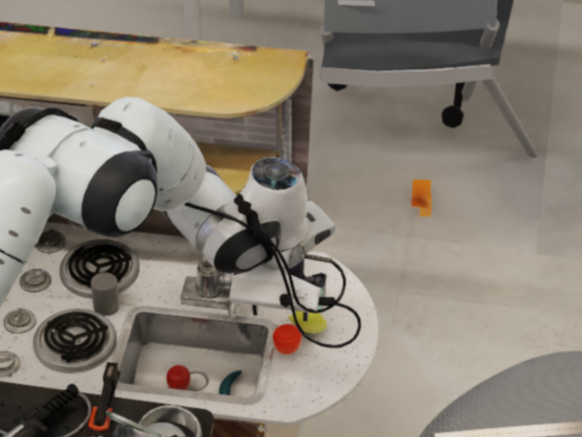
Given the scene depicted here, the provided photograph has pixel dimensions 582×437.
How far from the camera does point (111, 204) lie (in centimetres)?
179.4

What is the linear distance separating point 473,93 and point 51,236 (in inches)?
60.93

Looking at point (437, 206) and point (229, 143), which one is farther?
point (437, 206)

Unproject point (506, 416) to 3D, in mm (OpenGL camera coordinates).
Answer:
(353, -324, -2540)

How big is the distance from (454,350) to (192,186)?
1.405 meters

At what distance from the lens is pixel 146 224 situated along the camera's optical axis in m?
2.708

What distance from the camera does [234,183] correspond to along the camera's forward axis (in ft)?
8.033

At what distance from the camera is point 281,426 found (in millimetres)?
2686

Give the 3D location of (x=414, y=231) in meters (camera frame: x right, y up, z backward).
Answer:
(0.283, -0.029, -3.544)

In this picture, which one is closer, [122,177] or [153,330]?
[122,177]

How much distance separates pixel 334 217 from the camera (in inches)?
140.74

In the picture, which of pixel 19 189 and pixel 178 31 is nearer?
pixel 19 189

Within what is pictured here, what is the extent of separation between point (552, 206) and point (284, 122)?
1313 mm

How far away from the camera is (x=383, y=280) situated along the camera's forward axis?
11.245 feet

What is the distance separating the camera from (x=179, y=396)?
8.028 ft

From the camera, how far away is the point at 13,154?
5.811 ft

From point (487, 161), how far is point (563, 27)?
603mm

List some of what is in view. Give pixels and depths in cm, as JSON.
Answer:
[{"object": "metal ruler", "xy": [546, 431], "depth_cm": 251.3}]
